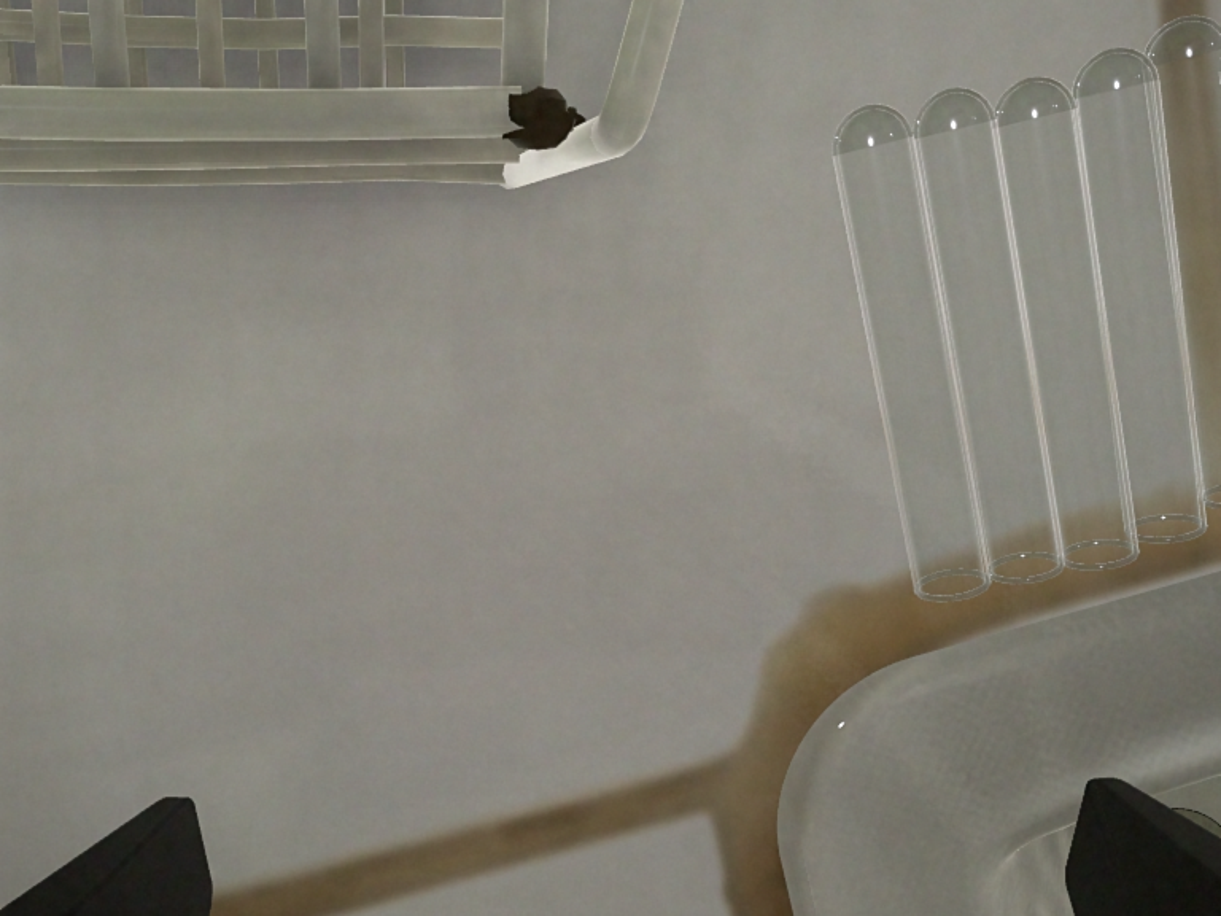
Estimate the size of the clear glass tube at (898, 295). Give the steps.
Physical span: about 7.2 cm
Edge pixels: (866, 105), (952, 601)
Span in the image = sqrt((952 - 866)^2 + (601 - 105)^2) = 503 px
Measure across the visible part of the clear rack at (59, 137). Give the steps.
Physical span: about 2.1 cm
Edge pixels: (341, 16), (341, 182)
Span in the image = 182 - 16 = 166 px
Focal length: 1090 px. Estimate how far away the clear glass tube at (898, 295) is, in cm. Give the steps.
Distance from the camera = focal length * physical span / span in the image = 1090 * 7.2 / 503 = 15.6 cm
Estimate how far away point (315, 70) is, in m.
0.083
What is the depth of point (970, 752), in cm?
17.4
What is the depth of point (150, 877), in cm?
9.8
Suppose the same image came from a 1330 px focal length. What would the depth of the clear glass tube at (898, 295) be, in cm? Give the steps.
Distance from the camera = focal length * physical span / span in the image = 1330 * 7.2 / 503 = 19.0 cm
